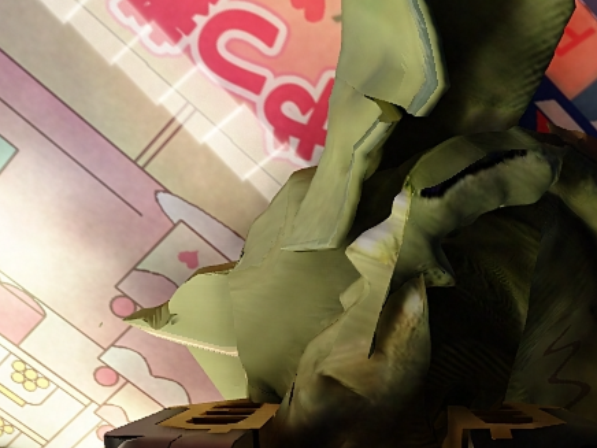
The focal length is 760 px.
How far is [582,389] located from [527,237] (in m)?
0.05

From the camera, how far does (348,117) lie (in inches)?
6.35

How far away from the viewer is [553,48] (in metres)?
0.16

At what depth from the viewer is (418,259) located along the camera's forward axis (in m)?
0.14

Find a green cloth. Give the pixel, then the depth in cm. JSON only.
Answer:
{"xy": [378, 321], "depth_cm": 14.4}

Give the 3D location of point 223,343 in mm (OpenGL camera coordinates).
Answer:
(-19, -31, -200)

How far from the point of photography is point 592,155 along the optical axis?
0.536ft

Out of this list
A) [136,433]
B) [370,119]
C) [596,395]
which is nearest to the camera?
[136,433]

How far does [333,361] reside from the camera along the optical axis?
0.485 ft

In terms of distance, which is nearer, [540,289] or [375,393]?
[375,393]

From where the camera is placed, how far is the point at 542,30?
0.16m

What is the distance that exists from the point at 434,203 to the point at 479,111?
0.04m

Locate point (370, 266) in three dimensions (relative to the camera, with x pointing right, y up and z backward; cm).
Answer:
(1.4, -0.8, -15.1)

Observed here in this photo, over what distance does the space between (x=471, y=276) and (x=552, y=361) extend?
42 millimetres

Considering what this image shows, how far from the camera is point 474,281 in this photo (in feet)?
0.54

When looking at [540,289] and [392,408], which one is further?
[540,289]

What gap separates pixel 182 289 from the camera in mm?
195
